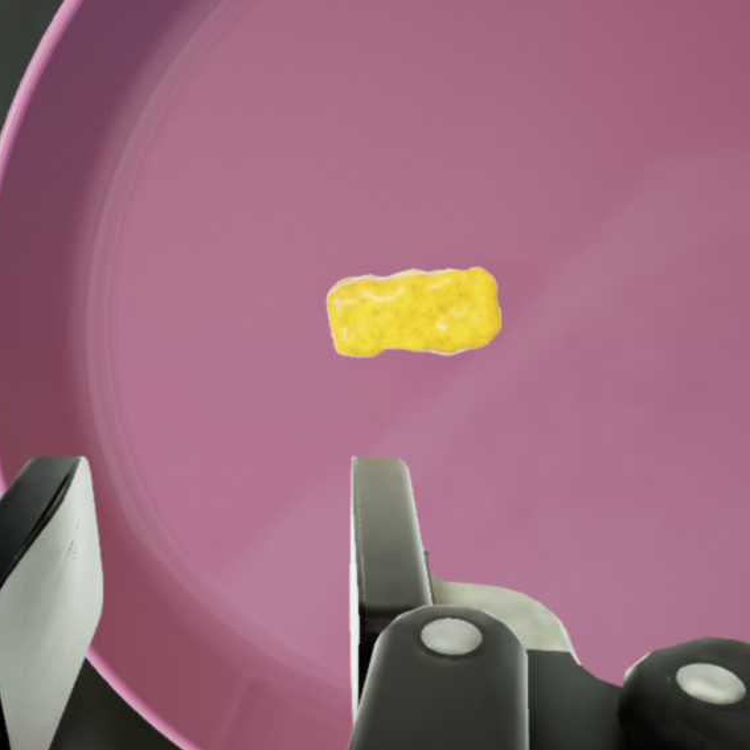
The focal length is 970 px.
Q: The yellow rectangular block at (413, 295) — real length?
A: 2.8cm
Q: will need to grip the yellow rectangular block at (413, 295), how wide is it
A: 1.3cm
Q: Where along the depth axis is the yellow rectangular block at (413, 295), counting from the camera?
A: 15.8cm
